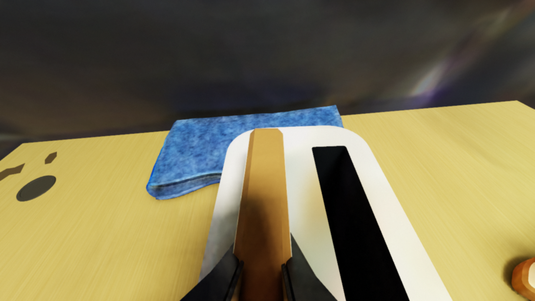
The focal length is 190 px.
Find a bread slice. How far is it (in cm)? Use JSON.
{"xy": [260, 274], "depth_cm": 6.0}
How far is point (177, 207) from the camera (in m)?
0.321
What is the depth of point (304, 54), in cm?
34.9
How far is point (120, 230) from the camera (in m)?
0.299
